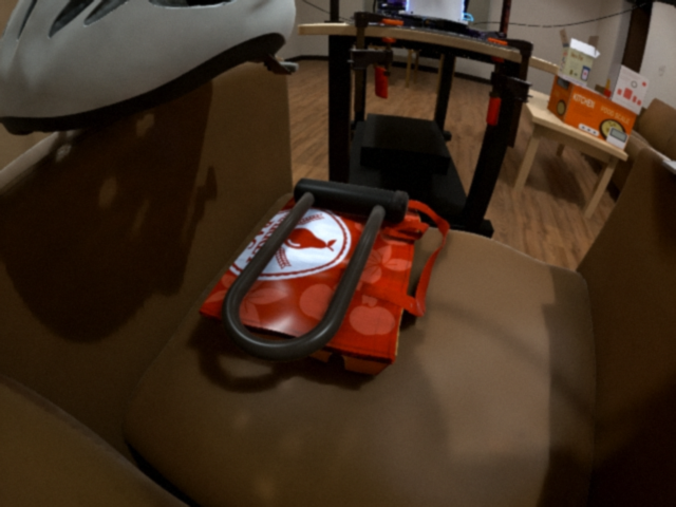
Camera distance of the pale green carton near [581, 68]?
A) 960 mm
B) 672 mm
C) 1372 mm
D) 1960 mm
A) 960 mm

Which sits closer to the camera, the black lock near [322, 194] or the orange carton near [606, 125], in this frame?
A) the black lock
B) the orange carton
A) the black lock

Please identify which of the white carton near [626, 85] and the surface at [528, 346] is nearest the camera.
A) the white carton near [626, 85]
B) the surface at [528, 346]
B) the surface at [528, 346]

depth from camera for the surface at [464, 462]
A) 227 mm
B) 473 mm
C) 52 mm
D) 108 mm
A) 227 mm

